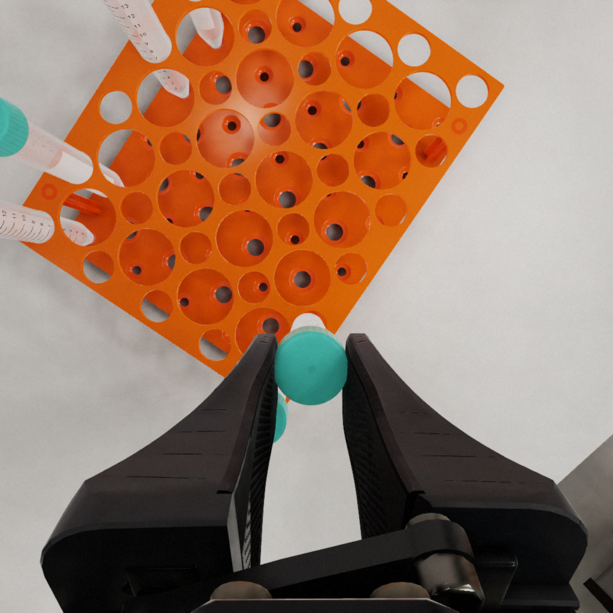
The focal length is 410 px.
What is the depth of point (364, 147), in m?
0.257
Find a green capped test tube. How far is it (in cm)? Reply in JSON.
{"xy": [30, 224], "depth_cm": 19.1}
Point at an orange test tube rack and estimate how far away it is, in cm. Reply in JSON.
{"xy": [197, 258], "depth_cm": 25.8}
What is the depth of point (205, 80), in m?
0.252
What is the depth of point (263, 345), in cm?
10.8
